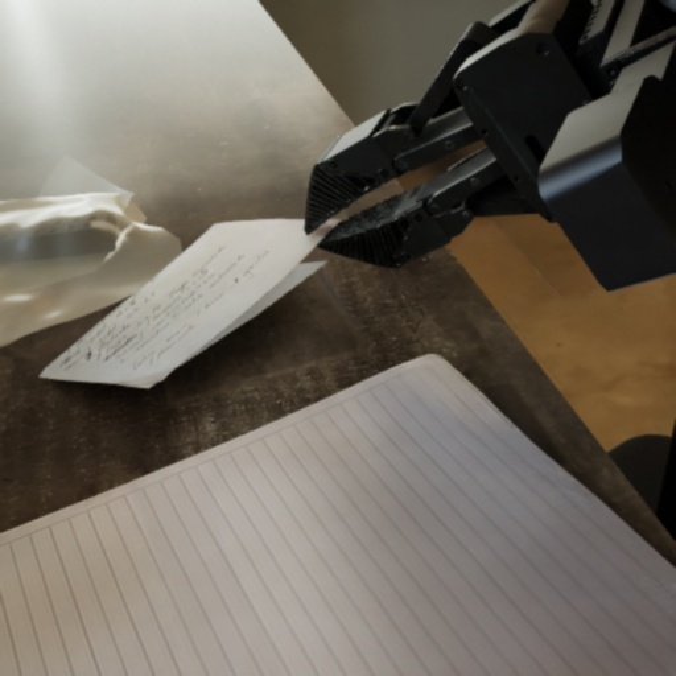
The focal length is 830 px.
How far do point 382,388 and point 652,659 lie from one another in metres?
0.166

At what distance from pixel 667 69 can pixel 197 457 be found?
0.786 feet

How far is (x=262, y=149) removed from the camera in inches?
25.71

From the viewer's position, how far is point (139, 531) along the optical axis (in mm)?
333

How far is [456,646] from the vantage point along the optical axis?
280mm

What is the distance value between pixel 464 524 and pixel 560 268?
1.974 metres

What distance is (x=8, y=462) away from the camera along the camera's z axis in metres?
0.376

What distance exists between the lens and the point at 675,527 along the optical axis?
0.837 meters

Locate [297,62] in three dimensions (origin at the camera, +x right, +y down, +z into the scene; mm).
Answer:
(-40, -276, 830)

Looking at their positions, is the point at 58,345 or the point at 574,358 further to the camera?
the point at 574,358

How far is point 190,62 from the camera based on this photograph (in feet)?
2.815

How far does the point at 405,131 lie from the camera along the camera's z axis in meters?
0.370

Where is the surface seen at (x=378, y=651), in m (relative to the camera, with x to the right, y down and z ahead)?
(0.014, 0.106, 0.281)

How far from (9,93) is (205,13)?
0.301m

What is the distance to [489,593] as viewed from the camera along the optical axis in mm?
296

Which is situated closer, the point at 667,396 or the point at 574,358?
the point at 667,396

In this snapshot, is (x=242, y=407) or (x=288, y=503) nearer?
(x=288, y=503)
